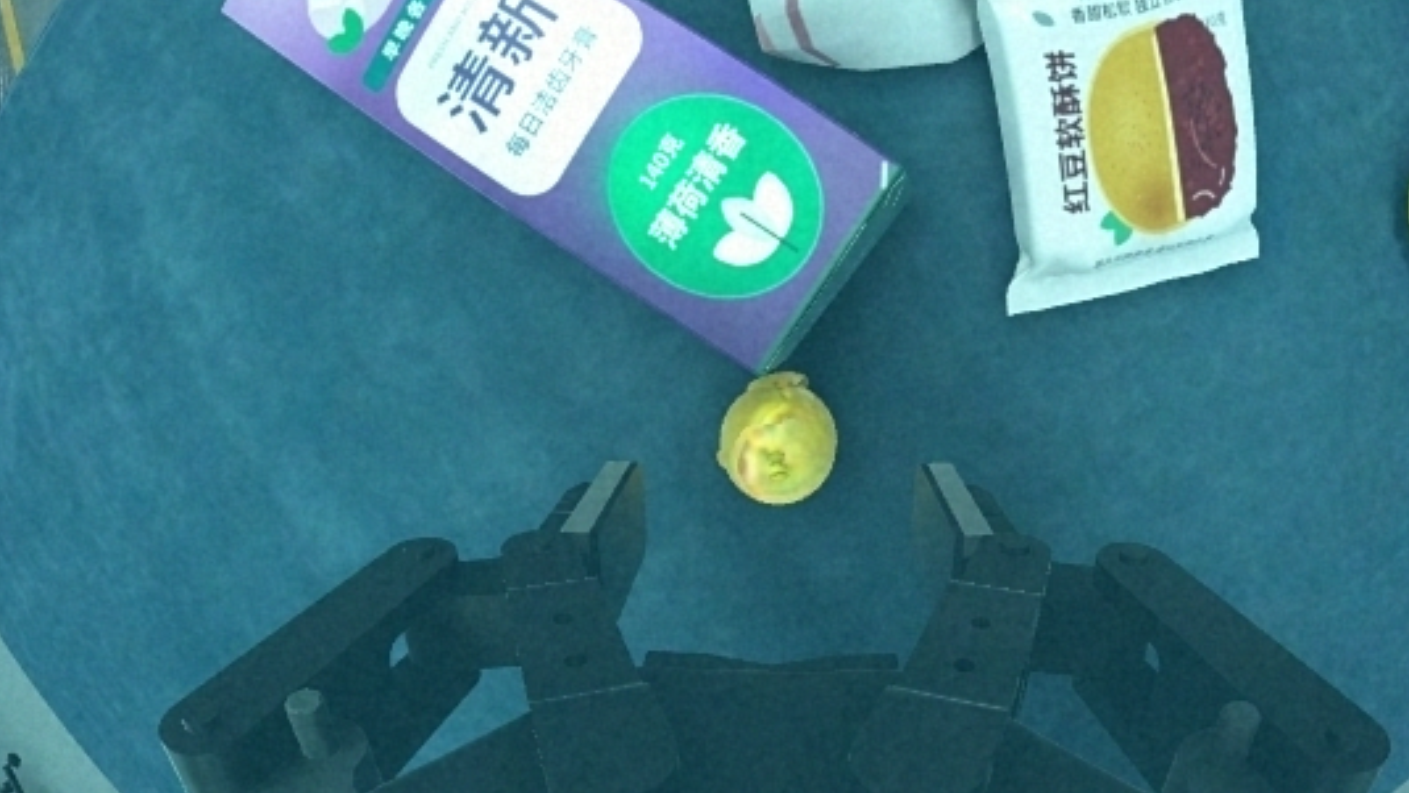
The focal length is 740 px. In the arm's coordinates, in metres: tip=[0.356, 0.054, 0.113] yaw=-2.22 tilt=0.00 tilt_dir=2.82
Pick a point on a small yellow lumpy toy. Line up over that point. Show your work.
Small yellow lumpy toy: at (783, 449)
Where the gripper would land: (779, 471)
Error right in the image ≈ 0.001 m
Error up in the image ≈ 0.005 m
Image right, in the arm's axes = (cos(yaw), sin(yaw)) = (cos(-2.22), sin(-2.22)) = (-0.605, -0.797)
Image up, in the arm's axes = (-sin(yaw), cos(yaw)) = (0.797, -0.605)
Move = error right · image right + error up · image up = 0.001 · (-0.605, -0.797) + 0.005 · (0.797, -0.605) = (0.003, -0.004) m
Goal = tip + move = (0.356, 0.054) + (0.003, -0.004) = (0.359, 0.050) m
Distance to move = √(0.003² + (-0.004)²) = 0.005 m
Lined up before moving (within 0.02 m)? 0.005 < 0.02, so yes
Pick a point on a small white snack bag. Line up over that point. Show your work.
Small white snack bag: at (1154, 133)
Where the gripper would land: (779, 471)
Error right in the image ≈ 0.092 m
Error up in the image ≈ 0.082 m
Image right, in the arm's axes = (cos(yaw), sin(yaw)) = (cos(-2.22), sin(-2.22)) = (-0.605, -0.797)
Image up, in the arm's axes = (-sin(yaw), cos(yaw)) = (0.797, -0.605)
Move = error right · image right + error up · image up = 0.092 · (-0.605, -0.797) + 0.082 · (0.797, -0.605) = (0.010, -0.123) m
Goal = tip + move = (0.356, 0.054) + (0.010, -0.123) = (0.366, -0.069) m
Distance to move = √(0.010² + (-0.123)²) = 0.123 m
Lined up before moving (within 0.02 m)? 0.123 ≥ 0.02, so no
